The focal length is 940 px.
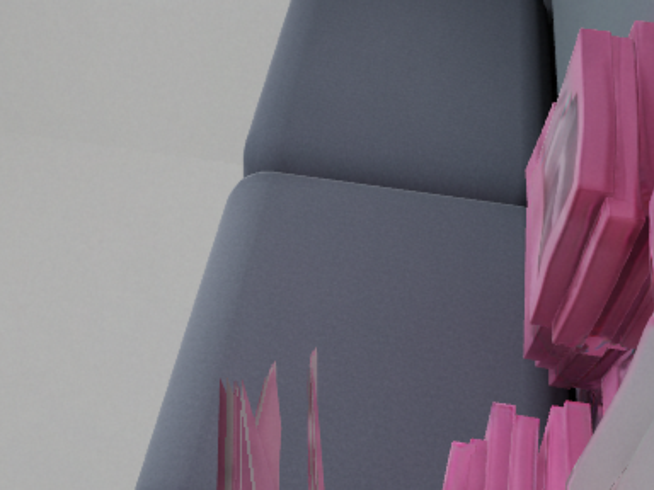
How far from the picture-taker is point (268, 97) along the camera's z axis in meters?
1.452

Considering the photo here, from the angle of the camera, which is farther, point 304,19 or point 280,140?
point 304,19

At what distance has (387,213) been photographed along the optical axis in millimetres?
1264

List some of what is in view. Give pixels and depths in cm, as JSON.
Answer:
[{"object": "pink box", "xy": [586, 155], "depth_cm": 61.1}]

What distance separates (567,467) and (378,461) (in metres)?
0.409

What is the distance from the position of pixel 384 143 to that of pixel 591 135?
2.476ft

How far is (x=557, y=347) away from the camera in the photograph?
94.3 centimetres

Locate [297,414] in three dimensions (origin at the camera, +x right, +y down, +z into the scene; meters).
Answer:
(-0.033, 0.185, 1.027)

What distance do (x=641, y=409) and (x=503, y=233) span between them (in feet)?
2.677

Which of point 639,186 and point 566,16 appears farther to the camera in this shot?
point 566,16

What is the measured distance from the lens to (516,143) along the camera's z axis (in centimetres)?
138.9

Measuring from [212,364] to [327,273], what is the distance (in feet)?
0.659

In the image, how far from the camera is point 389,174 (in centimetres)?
136.2

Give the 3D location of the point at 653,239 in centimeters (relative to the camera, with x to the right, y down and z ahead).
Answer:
(19.8, -0.4, 57.8)

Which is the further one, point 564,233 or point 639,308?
point 639,308

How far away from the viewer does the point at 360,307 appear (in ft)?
3.750

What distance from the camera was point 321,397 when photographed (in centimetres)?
104.5

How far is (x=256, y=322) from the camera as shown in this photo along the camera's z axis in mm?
1115
